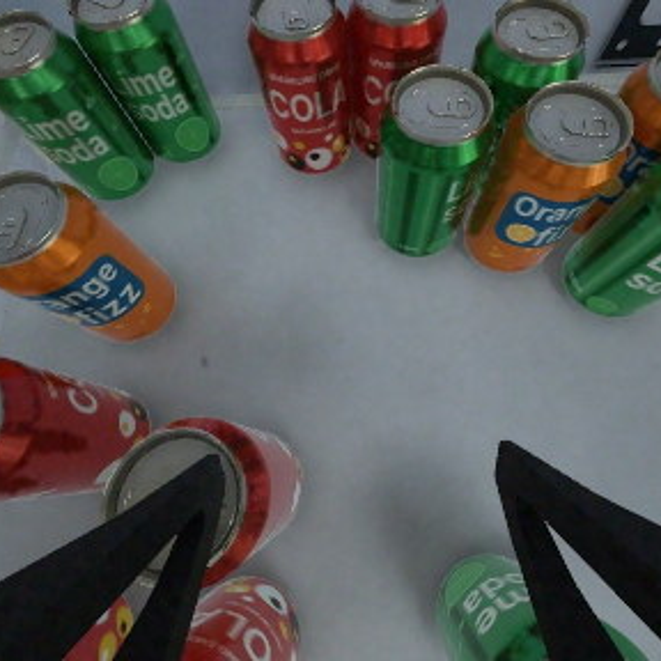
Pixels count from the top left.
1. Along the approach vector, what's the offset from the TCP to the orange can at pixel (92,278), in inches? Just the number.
4.4
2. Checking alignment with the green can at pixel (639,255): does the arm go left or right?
right
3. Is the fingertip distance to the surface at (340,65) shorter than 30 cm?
yes
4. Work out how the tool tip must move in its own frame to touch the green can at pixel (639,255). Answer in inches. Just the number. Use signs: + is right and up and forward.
(6.2, 1.3, 4.9)
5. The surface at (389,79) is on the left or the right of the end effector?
right
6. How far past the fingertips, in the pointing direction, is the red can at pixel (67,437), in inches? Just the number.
2.2
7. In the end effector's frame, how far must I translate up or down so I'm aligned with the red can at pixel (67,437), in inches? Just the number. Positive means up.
-1.5
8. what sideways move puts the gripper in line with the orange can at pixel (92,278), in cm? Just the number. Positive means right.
-14.5
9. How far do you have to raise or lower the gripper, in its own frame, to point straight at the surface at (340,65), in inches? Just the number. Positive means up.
5.4
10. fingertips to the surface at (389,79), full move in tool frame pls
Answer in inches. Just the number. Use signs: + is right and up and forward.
(0.8, 5.1, 8.4)
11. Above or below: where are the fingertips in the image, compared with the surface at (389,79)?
below
